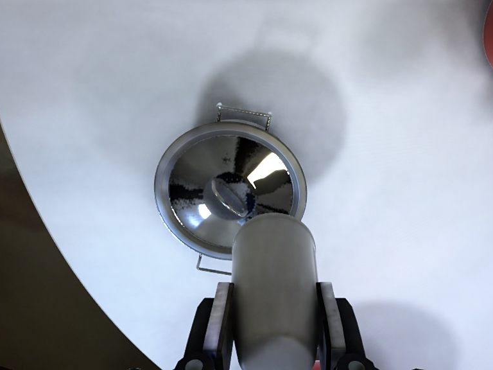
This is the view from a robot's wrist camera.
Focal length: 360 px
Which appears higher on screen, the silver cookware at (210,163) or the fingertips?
The silver cookware at (210,163)

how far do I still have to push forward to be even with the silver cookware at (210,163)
~90 mm

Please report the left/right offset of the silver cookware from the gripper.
Left: 41 mm

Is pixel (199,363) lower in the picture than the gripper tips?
Yes

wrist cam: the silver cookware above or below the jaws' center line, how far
Up: 29 mm

